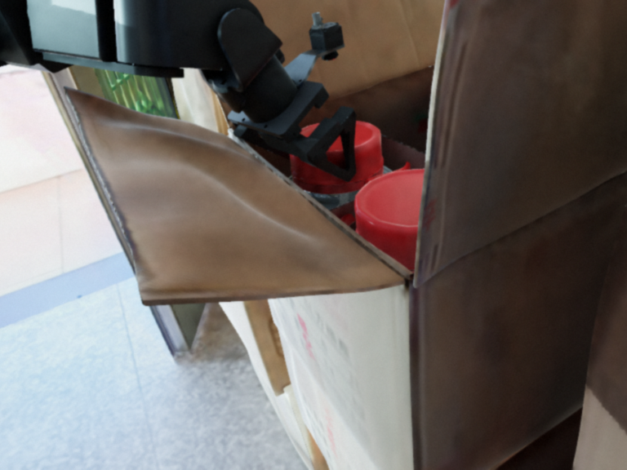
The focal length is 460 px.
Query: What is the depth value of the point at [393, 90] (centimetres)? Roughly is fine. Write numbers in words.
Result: sixty-six centimetres
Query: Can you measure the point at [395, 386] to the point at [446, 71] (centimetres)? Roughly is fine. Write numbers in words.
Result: twenty-six centimetres
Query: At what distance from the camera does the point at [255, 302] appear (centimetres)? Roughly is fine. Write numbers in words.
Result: seventy-four centimetres
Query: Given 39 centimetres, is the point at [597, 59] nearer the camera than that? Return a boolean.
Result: true
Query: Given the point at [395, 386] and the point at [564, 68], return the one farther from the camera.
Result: the point at [395, 386]
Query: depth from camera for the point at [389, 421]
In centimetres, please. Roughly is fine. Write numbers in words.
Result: forty-one centimetres
